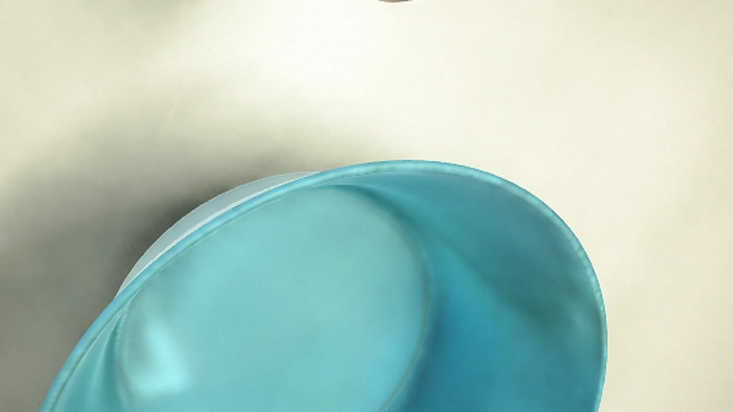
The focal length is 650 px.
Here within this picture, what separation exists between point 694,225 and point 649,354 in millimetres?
69

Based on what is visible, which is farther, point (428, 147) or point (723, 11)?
point (723, 11)

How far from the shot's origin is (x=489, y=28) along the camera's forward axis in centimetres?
23.0

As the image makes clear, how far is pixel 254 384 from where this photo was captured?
0.23 meters

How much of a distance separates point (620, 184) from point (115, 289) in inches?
8.16

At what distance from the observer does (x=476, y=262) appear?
22.6 cm

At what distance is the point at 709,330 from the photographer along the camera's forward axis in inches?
13.86

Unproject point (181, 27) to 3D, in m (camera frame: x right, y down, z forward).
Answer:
(-0.053, -0.051, 0.184)

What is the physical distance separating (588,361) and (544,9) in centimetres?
12.2

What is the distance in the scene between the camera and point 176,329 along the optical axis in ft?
0.70

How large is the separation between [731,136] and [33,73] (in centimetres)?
28.5

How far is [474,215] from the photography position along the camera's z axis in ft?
0.65

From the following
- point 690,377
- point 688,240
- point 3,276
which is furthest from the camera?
point 690,377

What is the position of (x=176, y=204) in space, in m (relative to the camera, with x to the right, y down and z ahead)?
(-0.060, -0.001, 0.201)

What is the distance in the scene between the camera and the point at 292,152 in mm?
213

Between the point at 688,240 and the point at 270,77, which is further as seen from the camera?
the point at 688,240

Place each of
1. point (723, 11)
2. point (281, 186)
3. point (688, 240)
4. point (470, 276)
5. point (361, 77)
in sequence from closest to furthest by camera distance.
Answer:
point (281, 186) < point (361, 77) < point (470, 276) < point (723, 11) < point (688, 240)

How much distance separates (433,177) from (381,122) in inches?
2.30

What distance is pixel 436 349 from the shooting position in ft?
0.86

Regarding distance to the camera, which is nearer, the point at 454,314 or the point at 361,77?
the point at 361,77

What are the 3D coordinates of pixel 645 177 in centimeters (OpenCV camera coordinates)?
(11.9, -1.2, 29.0)

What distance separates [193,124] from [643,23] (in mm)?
176

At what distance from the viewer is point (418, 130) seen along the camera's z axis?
0.759ft
